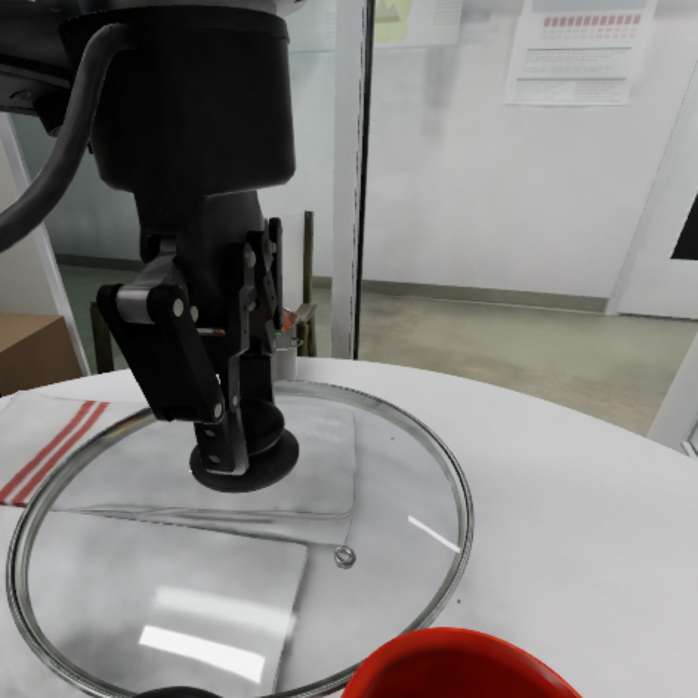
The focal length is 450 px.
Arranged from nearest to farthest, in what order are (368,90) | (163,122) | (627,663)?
(163,122) < (627,663) < (368,90)

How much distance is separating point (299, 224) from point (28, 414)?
0.954 m

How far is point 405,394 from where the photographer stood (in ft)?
1.571

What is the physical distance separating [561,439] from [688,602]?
16.5 cm

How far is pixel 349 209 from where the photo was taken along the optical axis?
4.063ft

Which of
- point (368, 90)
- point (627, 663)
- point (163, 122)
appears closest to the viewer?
point (163, 122)

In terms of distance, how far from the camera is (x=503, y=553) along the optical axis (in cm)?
28.8

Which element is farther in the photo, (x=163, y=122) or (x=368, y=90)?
(x=368, y=90)

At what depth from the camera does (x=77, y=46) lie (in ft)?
0.464

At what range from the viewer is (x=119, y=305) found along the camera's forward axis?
134mm

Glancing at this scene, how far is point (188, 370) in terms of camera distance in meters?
0.147

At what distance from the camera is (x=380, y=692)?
0.150 metres

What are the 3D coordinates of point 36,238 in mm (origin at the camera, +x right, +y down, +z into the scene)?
(-1043, -349, 1488)

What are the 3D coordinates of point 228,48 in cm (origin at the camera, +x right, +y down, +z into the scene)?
(-3.6, -8.5, 14.3)

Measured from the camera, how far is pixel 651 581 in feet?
0.898

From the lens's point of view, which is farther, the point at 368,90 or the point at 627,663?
the point at 368,90

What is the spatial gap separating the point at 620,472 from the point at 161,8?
412 mm

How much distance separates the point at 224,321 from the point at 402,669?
15.1cm

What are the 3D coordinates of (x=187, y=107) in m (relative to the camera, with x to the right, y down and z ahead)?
(-0.049, -0.069, 0.142)

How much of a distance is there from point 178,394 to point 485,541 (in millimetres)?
240

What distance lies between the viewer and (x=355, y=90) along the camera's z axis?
113.8 cm

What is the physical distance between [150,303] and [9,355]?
59.97 inches
